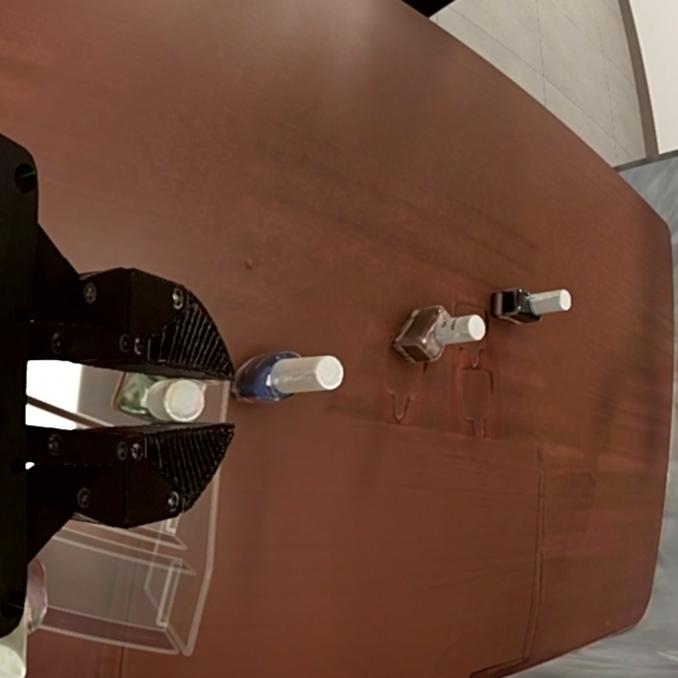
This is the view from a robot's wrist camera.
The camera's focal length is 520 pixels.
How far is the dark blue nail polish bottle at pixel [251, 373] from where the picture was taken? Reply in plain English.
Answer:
0.275 metres from the camera.
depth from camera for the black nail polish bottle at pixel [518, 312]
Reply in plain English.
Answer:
Estimated at 0.397 metres.
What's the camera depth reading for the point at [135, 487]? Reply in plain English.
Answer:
About 0.127 metres.
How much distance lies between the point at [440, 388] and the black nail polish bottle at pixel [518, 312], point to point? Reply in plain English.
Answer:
~0.089 metres
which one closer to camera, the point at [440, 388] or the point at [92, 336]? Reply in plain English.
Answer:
Going with the point at [92, 336].
